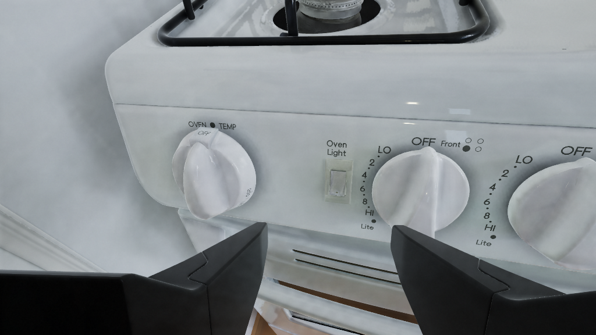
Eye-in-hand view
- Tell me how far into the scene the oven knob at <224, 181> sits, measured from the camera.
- Approximately 177 millimetres
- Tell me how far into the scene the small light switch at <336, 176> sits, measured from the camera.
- Approximately 174 millimetres
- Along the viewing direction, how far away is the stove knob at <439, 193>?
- Approximately 147 millimetres
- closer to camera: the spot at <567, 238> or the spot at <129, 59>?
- The spot at <567, 238>
